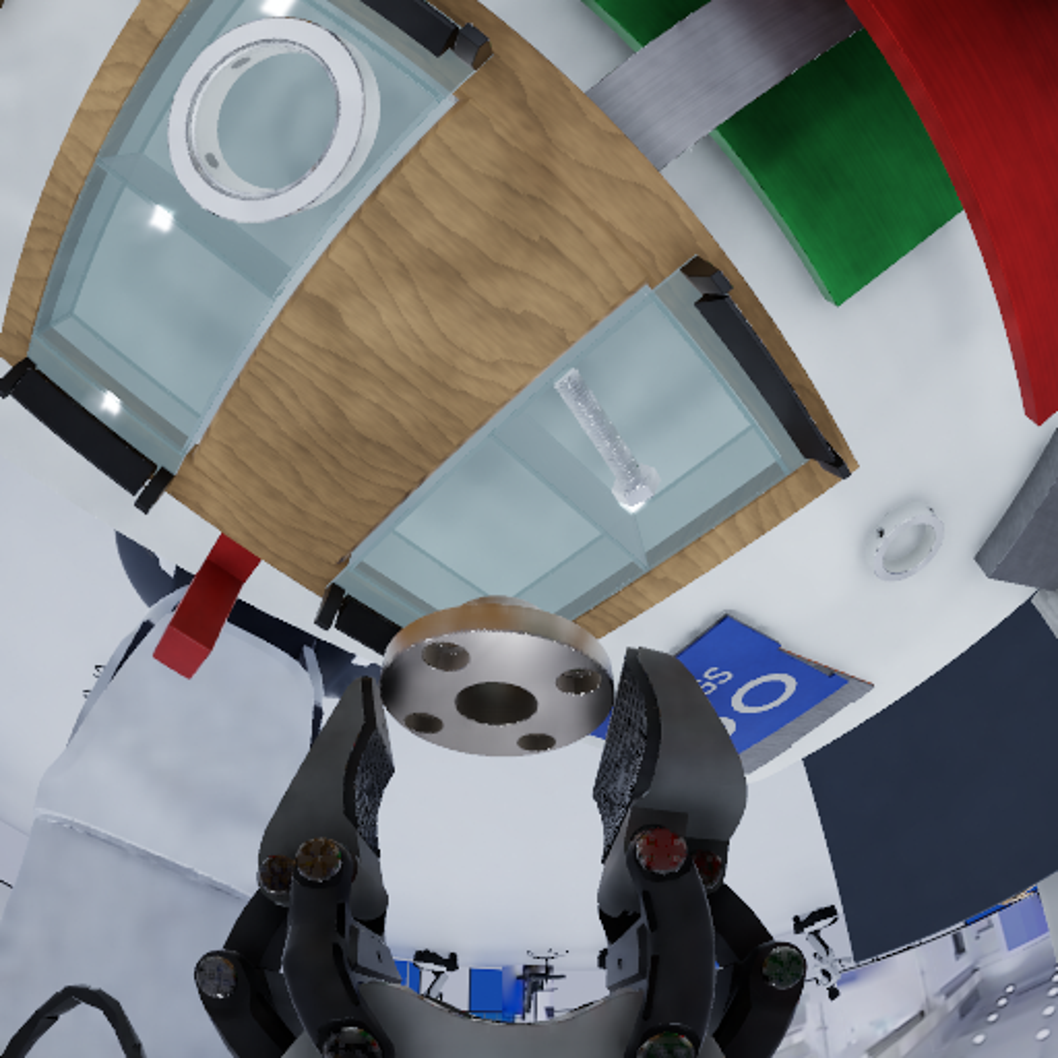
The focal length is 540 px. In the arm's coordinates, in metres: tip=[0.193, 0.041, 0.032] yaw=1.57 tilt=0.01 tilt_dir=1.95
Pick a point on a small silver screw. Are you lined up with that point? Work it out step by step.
Small silver screw: at (575, 393)
Going straight down, the gripper lands at: (504, 512)
Gap right in the picture ≈ 0.021 m
Gap up in the picture ≈ 0.046 m
Picture right, in the arm's axes = (cos(yaw), sin(yaw)) = (cos(1.57), sin(1.57)) = (0.001, 1.000)
Picture up, in the arm's axes = (-sin(yaw), cos(yaw)) = (-1.000, 0.001)
Move = gap right × picture right + gap up × picture up = 0.021 × (0.001, 1.000) + 0.046 × (-1.000, 0.001) = (-0.046, 0.021) m
Target = tip + move = (0.193, 0.041) + (-0.046, 0.021) = (0.147, 0.062) m
Length of the move = √((-0.046)² + 0.021²) = 0.051 m
Lined up (within 0.02 m)? 0.051 ≥ 0.02, so no
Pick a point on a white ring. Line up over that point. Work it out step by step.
White ring: at (930, 548)
Going straight down, the gripper lands at: (504, 512)
Gap right in the picture ≈ 0.231 m
Gap up in the picture ≈ -0.055 m
Picture right, in the arm's axes = (cos(yaw), sin(yaw)) = (cos(1.57), sin(1.57)) = (0.001, 1.000)
Picture up, in the arm's axes = (-sin(yaw), cos(yaw)) = (-1.000, 0.001)
Move = gap right × picture right + gap up × picture up = 0.231 × (0.001, 1.000) + (-0.055) × (-1.000, 0.001) = (0.055, 0.231) m
Target = tip + move = (0.193, 0.041) + (0.055, 0.231) = (0.248, 0.272) m
Length of the move = √(0.055² + 0.231²) = 0.237 m
Lined up already (within 0.02 m)? 0.237 ≥ 0.02, so no
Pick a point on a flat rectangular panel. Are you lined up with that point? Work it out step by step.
Flat rectangular panel: at (763, 747)
Going straight down, the gripper lands at: (504, 512)
Gap right in the picture ≈ 0.196 m
Gap up in the picture ≈ -0.272 m
Picture right, in the arm's axes = (cos(yaw), sin(yaw)) = (cos(1.57), sin(1.57)) = (0.001, 1.000)
Picture up, in the arm's axes = (-sin(yaw), cos(yaw)) = (-1.000, 0.001)
Move = gap right × picture right + gap up × picture up = 0.196 × (0.001, 1.000) + (-0.272) × (-1.000, 0.001) = (0.272, 0.196) m
Target = tip + move = (0.193, 0.041) + (0.272, 0.196) = (0.465, 0.237) m
Length of the move = √(0.272² + 0.196²) = 0.335 m
Lined up (within 0.02 m)? 0.335 ≥ 0.02, so no
